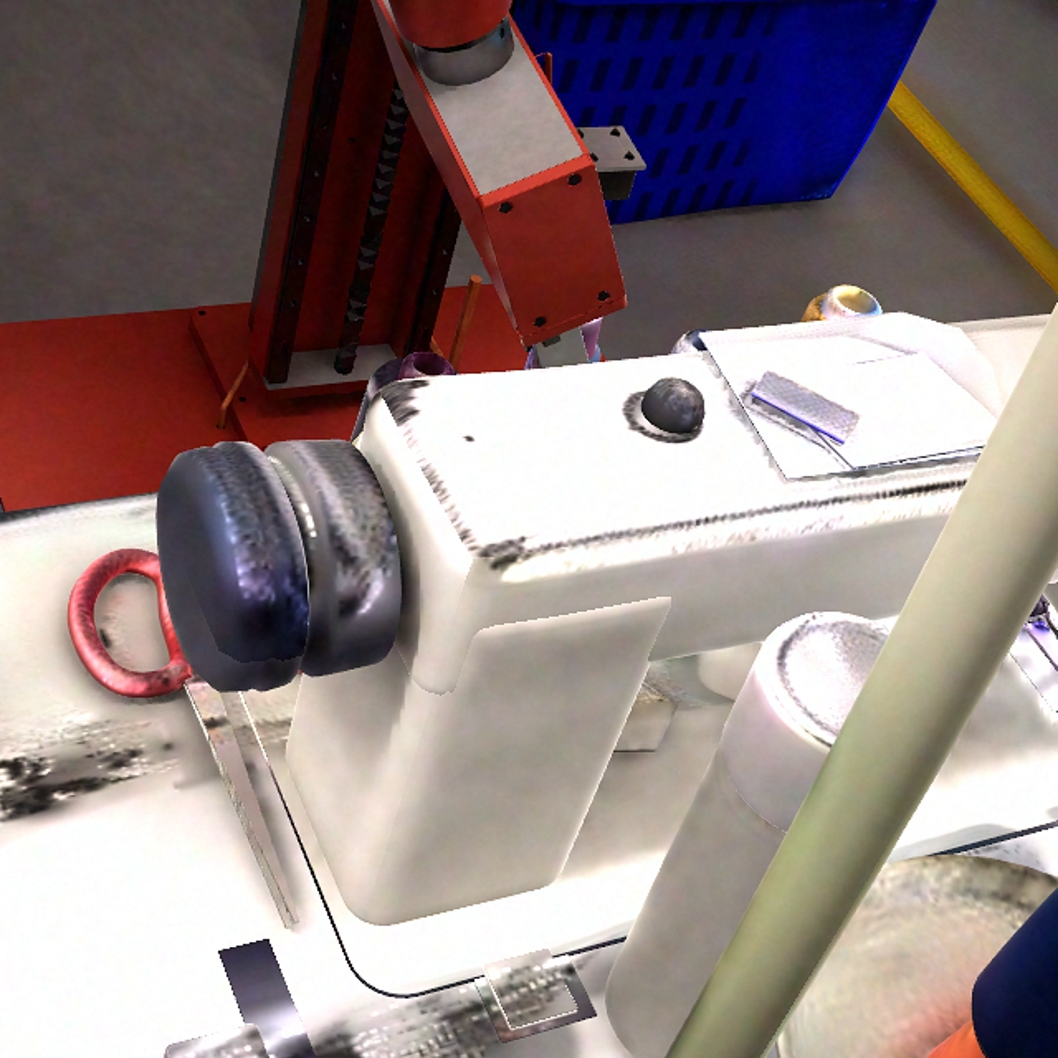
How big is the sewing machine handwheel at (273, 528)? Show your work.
Physical size ~ 7.1 cm
Edge pixels: (260, 449), (297, 671)
Apparent size = sqrt((297 - 260)**2 + (671 - 449)**2) = 225 px
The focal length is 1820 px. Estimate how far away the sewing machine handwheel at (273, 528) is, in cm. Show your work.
Depth = focal length * physical size / apparent size = 1820 * 7.1 / 225 = 57.4 cm
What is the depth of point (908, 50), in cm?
229.2
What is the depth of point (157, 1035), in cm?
64.4
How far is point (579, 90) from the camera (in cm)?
211.5
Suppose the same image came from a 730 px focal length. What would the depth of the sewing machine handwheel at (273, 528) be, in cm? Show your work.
Depth = focal length * physical size / apparent size = 730 * 7.1 / 225 = 23.0 cm
